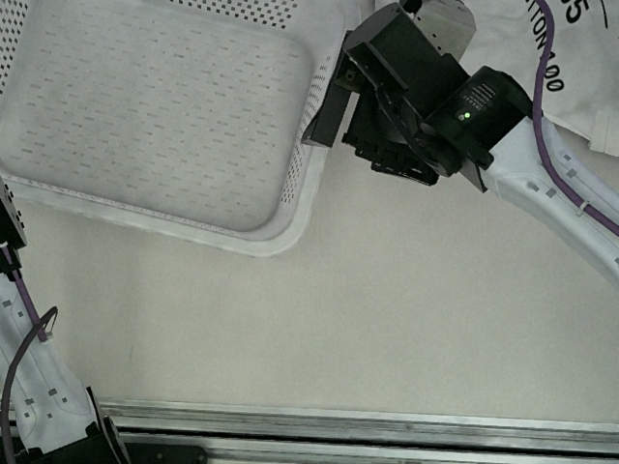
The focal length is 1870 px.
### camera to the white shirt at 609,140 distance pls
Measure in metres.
1.76 m.

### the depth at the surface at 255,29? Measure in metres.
1.80 m.

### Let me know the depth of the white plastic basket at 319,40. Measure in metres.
1.76 m.

